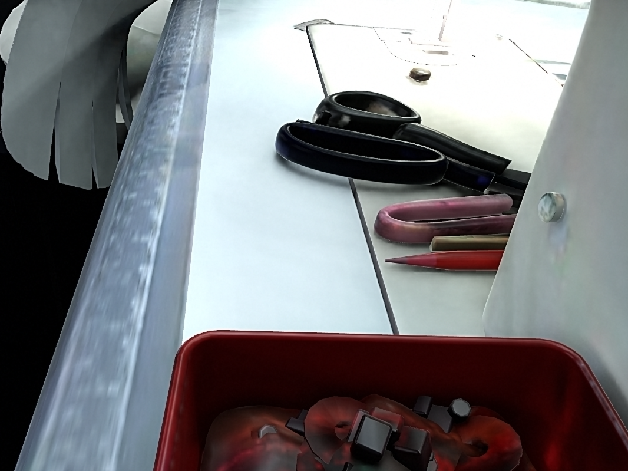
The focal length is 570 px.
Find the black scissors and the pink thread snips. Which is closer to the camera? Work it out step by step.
Black scissors: pixel (348, 150), depth ≈ 29.7 cm
Pink thread snips: pixel (387, 225), depth ≈ 24.1 cm
Comparison: 24.1 < 29.7
Closer: pink thread snips
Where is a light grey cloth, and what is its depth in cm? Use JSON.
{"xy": [62, 74], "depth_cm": 49.7}
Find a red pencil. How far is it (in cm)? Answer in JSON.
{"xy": [461, 260], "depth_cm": 23.0}
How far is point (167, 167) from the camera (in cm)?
28.2
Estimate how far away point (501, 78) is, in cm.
42.1
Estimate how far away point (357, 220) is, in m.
0.258
